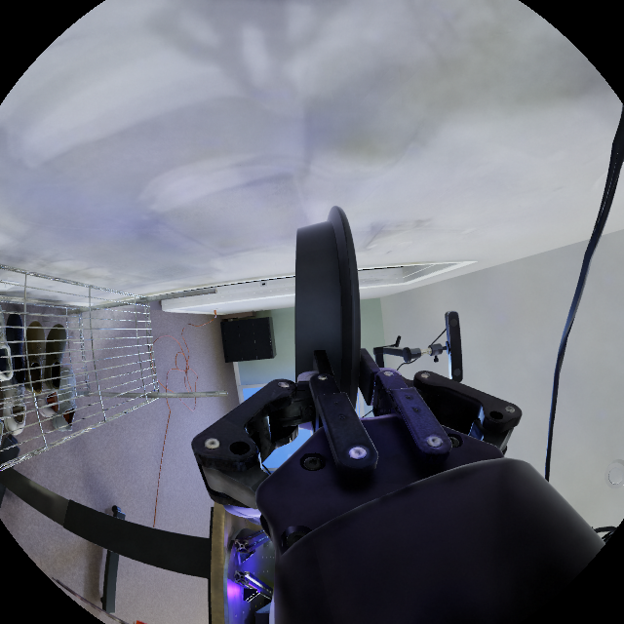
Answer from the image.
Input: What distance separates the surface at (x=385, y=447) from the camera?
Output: About 7.6 cm from the camera.
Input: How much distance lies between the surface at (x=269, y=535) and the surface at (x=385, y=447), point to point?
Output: Around 4.7 cm, point to point.
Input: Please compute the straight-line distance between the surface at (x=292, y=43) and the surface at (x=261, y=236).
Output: I get 48.1 cm.
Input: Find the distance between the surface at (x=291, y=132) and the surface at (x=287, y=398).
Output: Around 26.9 cm, point to point.
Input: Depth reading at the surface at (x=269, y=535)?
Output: Estimated at 5.5 cm.
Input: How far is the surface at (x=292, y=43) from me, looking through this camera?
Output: Close to 11.8 cm.
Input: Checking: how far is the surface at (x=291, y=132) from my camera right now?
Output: 23.6 cm.
